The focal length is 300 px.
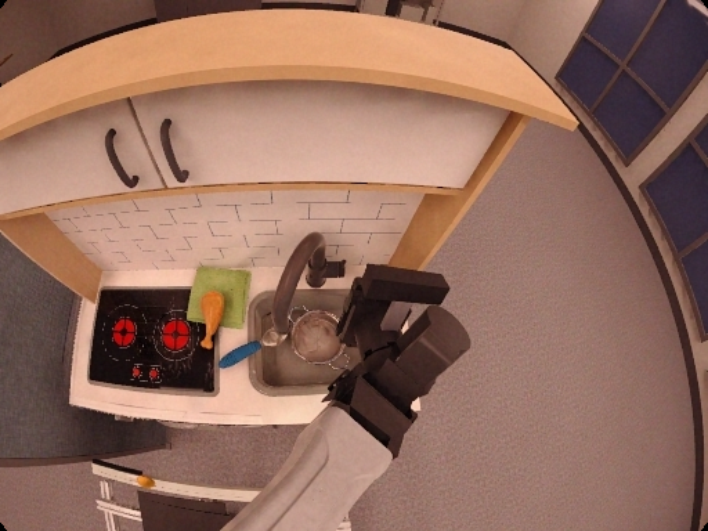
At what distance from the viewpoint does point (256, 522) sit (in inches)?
4.33

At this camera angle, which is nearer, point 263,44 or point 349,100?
point 263,44

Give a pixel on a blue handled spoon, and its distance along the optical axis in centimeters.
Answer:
(230, 358), 43.9 centimeters

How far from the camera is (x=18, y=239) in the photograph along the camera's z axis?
23.5cm

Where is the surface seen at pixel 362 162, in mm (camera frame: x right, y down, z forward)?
(8, -89, 249)

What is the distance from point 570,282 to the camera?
1.459m

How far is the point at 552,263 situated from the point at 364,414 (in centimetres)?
172.5

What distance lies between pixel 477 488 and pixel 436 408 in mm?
415

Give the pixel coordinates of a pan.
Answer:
[303, 335]

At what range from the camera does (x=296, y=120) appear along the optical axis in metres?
0.202

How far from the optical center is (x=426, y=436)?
3.298 feet

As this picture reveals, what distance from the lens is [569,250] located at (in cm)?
157.4

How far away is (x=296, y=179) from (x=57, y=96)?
20.9 cm

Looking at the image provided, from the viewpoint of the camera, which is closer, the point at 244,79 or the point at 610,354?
the point at 244,79

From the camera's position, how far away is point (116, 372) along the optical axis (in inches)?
15.49

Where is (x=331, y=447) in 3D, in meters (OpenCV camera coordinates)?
(-0.015, 0.121, 0.175)

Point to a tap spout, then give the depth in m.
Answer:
(293, 267), 0.339 m

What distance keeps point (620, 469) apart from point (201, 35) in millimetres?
2253

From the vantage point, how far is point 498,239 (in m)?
1.499

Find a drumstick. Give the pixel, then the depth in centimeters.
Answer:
[212,300], 44.9 centimeters

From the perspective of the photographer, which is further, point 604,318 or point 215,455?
point 604,318
